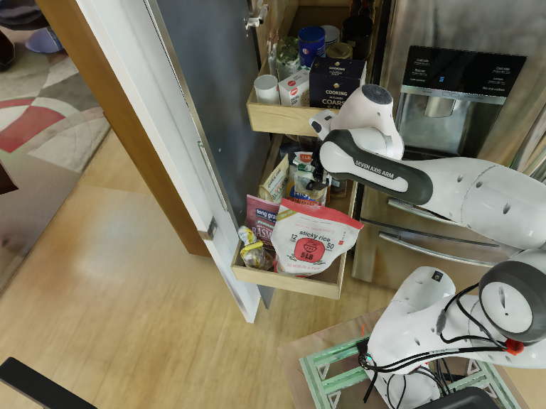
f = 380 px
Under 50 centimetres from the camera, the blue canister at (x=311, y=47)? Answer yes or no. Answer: no
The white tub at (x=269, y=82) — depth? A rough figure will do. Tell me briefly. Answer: The range from the camera to the white tub at (x=269, y=82) is 106 centimetres.
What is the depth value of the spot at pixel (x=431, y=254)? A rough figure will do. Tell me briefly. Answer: The camera is separated from the spot at pixel (x=431, y=254) by 151 centimetres.
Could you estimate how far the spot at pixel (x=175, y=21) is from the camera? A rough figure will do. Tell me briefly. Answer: The range from the camera to the spot at pixel (x=175, y=21) is 71 centimetres.
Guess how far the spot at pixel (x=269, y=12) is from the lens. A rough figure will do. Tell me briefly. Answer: The spot at pixel (x=269, y=12) appears at a camera distance of 120 centimetres.
